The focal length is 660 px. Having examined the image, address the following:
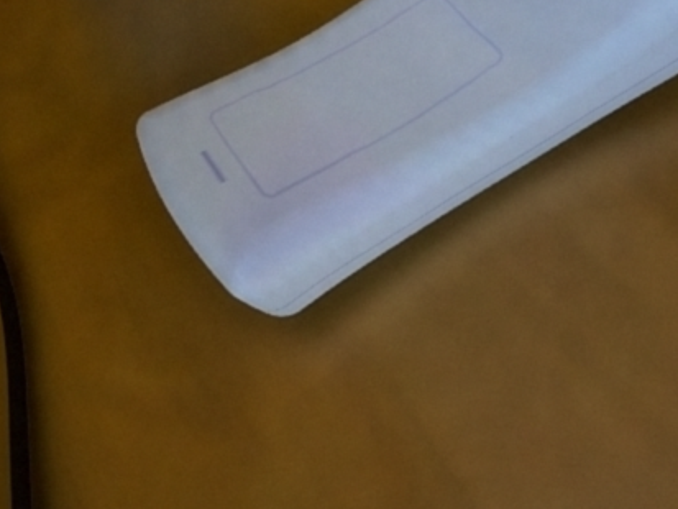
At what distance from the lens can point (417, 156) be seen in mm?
115

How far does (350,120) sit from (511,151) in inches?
1.23

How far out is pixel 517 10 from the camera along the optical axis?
4.80 inches

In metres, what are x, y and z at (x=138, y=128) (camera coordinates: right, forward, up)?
(-0.039, 0.124, 0.025)

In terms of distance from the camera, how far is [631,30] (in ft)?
0.375

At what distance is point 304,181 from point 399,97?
26 mm

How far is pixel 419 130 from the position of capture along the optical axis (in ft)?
0.386

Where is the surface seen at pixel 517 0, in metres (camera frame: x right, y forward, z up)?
(0.034, 0.122, 0.049)

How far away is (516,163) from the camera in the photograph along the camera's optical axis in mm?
130

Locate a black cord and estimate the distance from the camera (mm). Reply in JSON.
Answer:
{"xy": [15, 348], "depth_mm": 139}

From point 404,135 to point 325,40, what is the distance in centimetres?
2.9

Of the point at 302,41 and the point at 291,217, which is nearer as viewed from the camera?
the point at 291,217

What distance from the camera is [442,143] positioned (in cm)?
11.6

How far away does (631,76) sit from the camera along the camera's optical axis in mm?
123

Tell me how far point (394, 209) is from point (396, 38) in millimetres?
37

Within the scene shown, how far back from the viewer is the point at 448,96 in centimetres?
12.0
